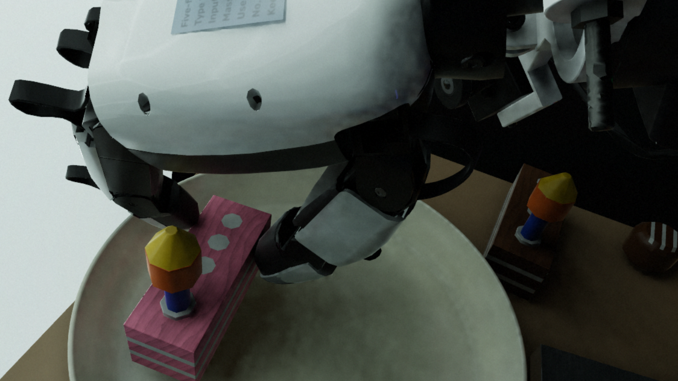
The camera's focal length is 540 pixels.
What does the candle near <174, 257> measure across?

1.8 cm

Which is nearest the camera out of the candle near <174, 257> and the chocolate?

the candle

